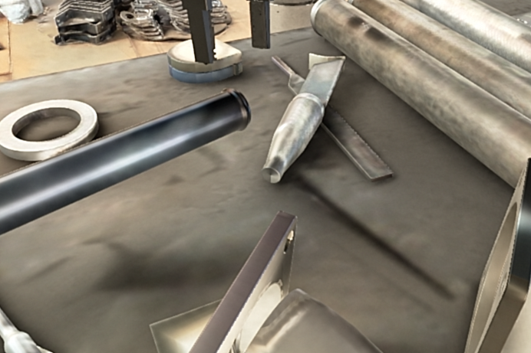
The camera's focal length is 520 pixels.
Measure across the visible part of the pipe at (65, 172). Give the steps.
Real span ≈ 3.0 cm
Endpoints: (57, 154), (78, 201)
Apparent span = √((78 - 57)² + (201 - 154)²) = 51 px
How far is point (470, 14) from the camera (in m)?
0.640
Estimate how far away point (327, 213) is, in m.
0.404
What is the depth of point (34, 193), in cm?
28.9
